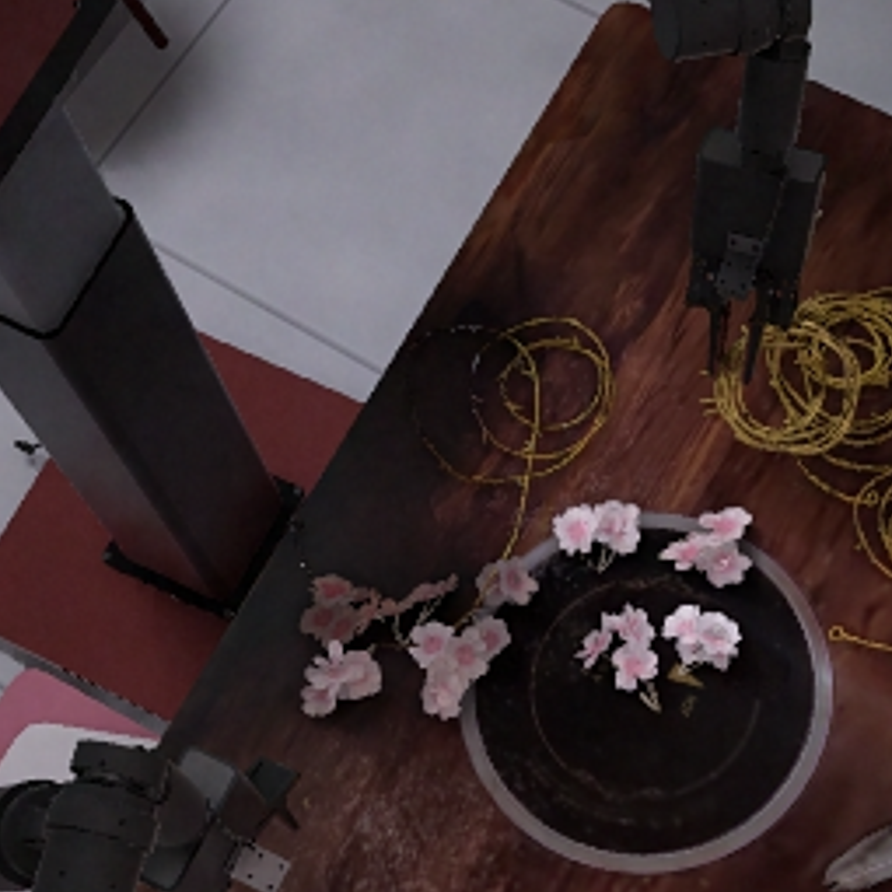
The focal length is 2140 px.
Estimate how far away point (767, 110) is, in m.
1.583
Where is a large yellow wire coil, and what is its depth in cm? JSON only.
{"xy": [865, 302], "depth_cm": 191.2}
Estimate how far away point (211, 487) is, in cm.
242.3
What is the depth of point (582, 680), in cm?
181.6
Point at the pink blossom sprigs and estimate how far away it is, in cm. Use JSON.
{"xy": [708, 641], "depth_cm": 178.5}
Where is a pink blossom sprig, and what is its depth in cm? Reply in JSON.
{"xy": [617, 526], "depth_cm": 183.6}
